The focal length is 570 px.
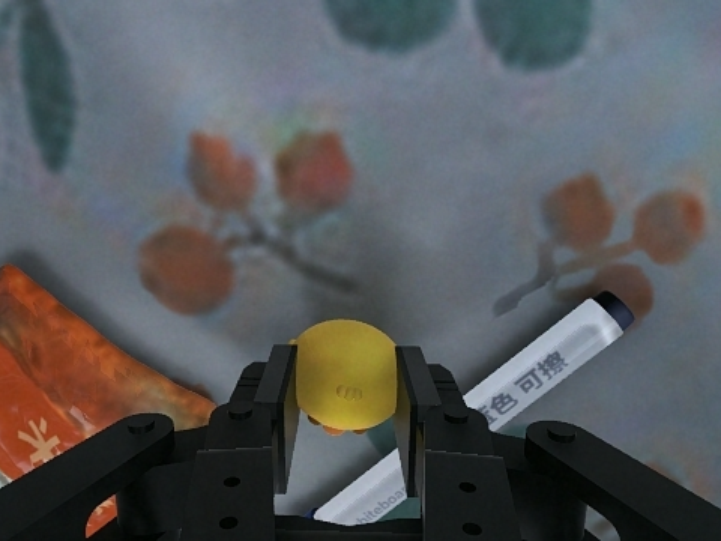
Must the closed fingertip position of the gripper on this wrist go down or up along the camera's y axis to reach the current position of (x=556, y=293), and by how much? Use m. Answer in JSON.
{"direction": "up", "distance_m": 0.024}

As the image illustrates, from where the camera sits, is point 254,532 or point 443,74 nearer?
point 254,532

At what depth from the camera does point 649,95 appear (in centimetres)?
16.7

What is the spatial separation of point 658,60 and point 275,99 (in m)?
0.107

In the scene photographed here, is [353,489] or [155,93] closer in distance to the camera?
[155,93]

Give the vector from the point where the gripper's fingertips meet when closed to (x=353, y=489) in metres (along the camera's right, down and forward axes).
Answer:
(0.002, 0.039, 0.031)

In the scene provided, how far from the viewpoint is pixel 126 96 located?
0.162 m

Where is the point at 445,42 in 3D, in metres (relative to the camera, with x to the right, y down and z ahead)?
(0.023, -0.063, 0.162)

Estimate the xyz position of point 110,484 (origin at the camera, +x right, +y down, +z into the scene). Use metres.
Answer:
(-0.041, 0.036, 0.092)

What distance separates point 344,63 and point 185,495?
11.9cm

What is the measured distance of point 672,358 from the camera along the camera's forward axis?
7.31 inches

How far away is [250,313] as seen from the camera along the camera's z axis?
0.586 ft

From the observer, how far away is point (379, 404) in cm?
14.4

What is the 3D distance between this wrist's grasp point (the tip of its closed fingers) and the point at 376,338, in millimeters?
16

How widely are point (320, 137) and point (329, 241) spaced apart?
0.031 meters

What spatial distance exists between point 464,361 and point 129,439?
0.111 metres

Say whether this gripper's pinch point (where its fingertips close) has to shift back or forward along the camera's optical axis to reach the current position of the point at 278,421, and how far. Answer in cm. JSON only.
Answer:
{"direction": "back", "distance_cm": 3.1}

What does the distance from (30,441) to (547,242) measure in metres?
0.166

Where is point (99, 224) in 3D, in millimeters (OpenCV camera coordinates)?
(-80, -14, 171)

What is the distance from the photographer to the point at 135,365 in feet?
0.574

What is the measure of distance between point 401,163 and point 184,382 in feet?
0.322

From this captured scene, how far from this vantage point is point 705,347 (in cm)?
18.5

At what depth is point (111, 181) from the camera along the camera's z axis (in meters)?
0.168

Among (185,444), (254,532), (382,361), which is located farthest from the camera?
(382,361)

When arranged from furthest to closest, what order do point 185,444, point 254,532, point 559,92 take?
point 559,92
point 185,444
point 254,532

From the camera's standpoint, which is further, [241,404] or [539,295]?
[539,295]

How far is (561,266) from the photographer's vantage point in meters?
0.178
